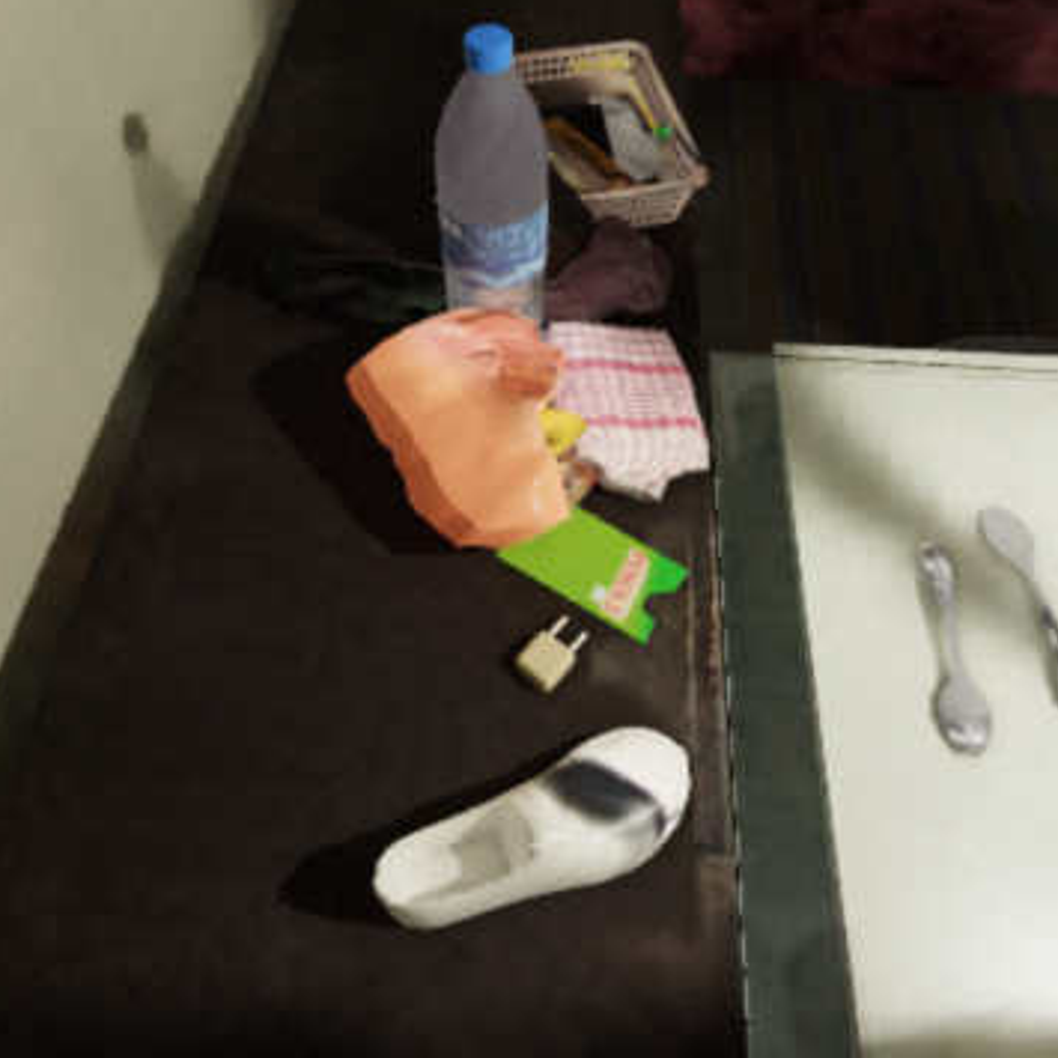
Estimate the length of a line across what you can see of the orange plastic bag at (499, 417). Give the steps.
True size ≈ 13.8 cm
Endpoints: (402, 471), (559, 385)
Apparent size = √((559 - 402)² + (471 - 385)²) = 179 px
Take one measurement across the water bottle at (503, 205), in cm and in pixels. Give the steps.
True size ≈ 8.1 cm
Endpoints: (438, 205), (548, 205)
Apparent size = 548 - 438 = 110 px
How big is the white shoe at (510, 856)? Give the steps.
True size ≈ 20.7 cm
Endpoints: (393, 917), (687, 765)
Apparent size = √((687 - 393)² + (917 - 765)²) = 331 px
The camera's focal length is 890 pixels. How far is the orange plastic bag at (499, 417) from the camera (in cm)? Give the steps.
Depth = focal length × true size / apparent size = 890 × 13.8 / 179 = 68.6 cm
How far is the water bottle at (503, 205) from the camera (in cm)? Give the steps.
Depth = focal length × true size / apparent size = 890 × 8.1 / 110 = 65.5 cm
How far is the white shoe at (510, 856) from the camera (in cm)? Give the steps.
Depth = focal length × true size / apparent size = 890 × 20.7 / 331 = 55.7 cm
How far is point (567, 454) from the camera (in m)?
0.71
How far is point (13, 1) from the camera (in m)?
0.66
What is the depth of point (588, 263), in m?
0.83
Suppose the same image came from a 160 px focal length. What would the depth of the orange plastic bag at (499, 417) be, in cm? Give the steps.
Depth = focal length × true size / apparent size = 160 × 13.8 / 179 = 12.3 cm
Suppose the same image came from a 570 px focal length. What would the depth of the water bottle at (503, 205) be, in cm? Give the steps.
Depth = focal length × true size / apparent size = 570 × 8.1 / 110 = 42.0 cm
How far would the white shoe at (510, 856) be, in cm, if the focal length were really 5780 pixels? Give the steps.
Depth = focal length × true size / apparent size = 5780 × 20.7 / 331 = 361.5 cm
